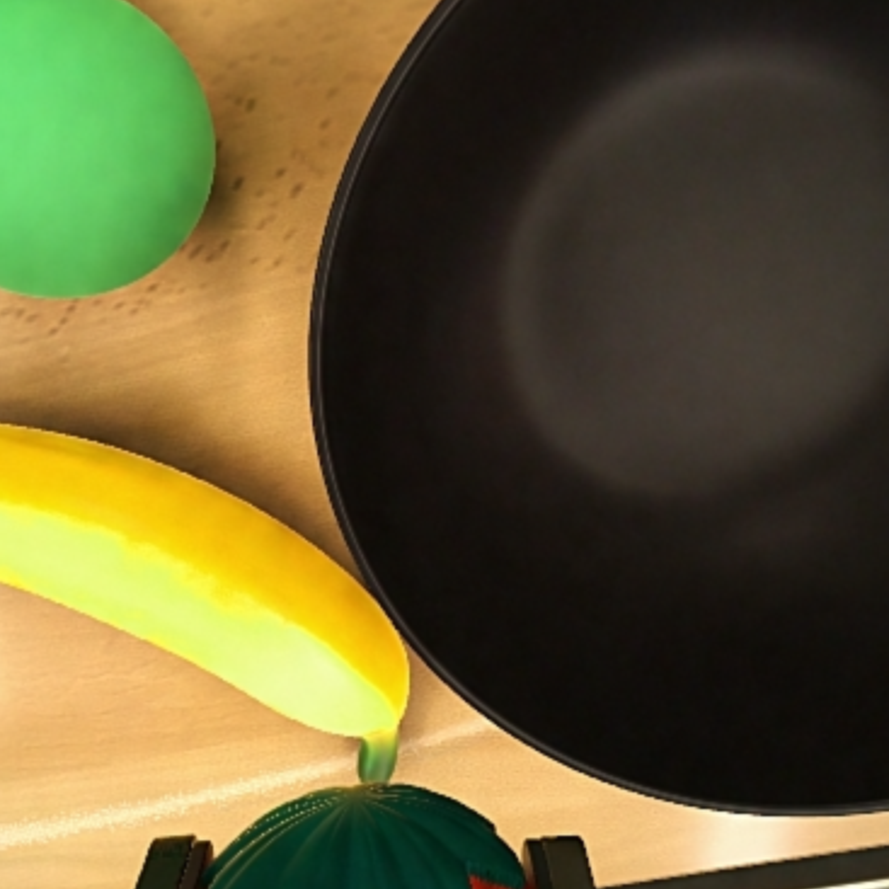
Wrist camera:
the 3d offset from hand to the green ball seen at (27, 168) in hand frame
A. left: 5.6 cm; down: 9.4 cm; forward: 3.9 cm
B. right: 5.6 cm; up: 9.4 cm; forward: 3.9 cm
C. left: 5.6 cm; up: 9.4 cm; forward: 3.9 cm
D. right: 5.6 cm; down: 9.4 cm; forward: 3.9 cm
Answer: C. left: 5.6 cm; up: 9.4 cm; forward: 3.9 cm
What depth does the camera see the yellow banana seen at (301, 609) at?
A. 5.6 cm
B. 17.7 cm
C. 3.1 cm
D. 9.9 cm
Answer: B. 17.7 cm
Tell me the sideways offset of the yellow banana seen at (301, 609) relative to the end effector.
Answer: Left: 1.7 cm.
